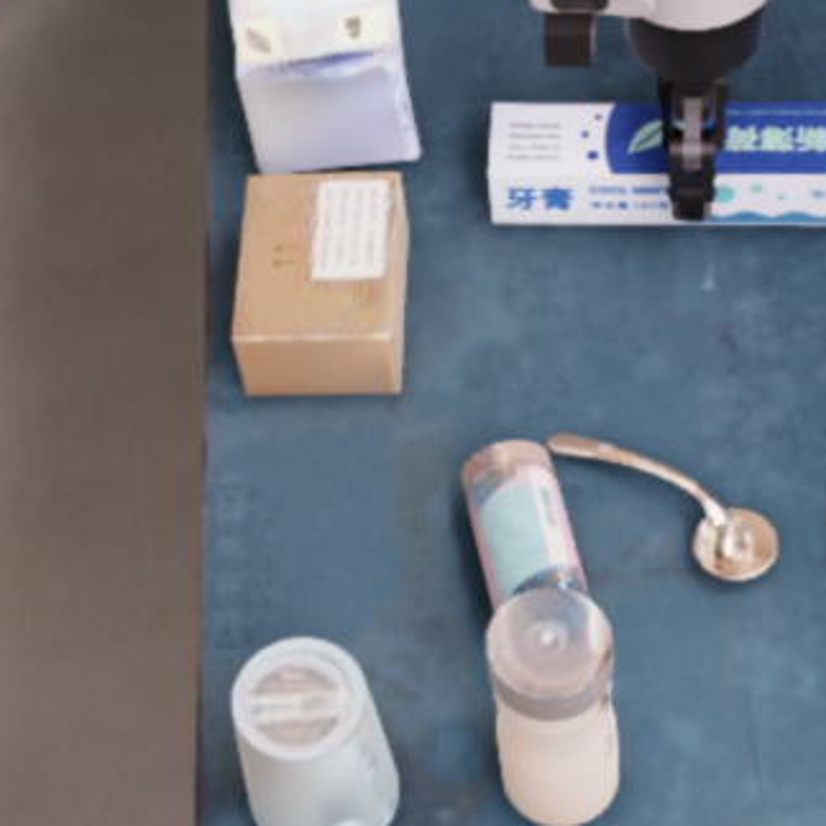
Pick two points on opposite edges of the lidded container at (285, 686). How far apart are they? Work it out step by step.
Real size ≈ 7.0 cm
Edges: (243, 762), (383, 734)
Apparent size = √((383 - 243)² + (762 - 734)²) = 143 px
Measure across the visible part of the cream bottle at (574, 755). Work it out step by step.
Real size ≈ 5.7 cm
Edges: (501, 761), (618, 753)
Apparent size = √((618 - 501)² + (761 - 753)²) = 117 px
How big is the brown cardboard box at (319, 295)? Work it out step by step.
Real size ≈ 12.8 cm
Edges: (319, 173), (319, 393)
Apparent size = 393 - 173 = 220 px
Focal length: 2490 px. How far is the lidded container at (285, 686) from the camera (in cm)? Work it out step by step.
Distance = focal length · real size / apparent size = 2490 · 7.0 / 143 = 121.9 cm
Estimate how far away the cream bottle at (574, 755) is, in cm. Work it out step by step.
Distance = focal length · real size / apparent size = 2490 · 5.7 / 117 = 121.3 cm
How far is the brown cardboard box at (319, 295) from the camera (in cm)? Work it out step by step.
Distance = focal length · real size / apparent size = 2490 · 12.8 / 220 = 144.9 cm
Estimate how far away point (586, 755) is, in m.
1.193
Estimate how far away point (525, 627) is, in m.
1.155
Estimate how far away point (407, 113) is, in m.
1.477
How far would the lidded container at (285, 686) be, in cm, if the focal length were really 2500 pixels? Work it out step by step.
Distance = focal length · real size / apparent size = 2500 · 7.0 / 143 = 122.4 cm
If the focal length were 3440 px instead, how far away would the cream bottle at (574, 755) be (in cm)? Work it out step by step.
Distance = focal length · real size / apparent size = 3440 · 5.7 / 117 = 167.6 cm
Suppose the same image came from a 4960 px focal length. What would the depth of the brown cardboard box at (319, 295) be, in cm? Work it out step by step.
Distance = focal length · real size / apparent size = 4960 · 12.8 / 220 = 288.6 cm
